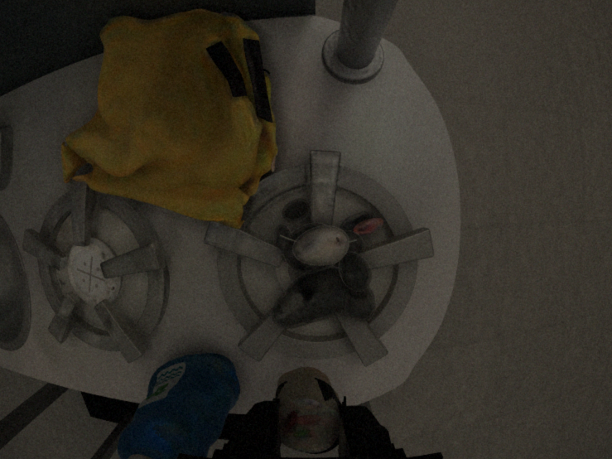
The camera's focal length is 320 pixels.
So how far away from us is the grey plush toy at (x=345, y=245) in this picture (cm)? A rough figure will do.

17

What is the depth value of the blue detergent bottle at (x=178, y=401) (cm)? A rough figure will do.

15

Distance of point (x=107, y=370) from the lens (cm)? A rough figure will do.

22

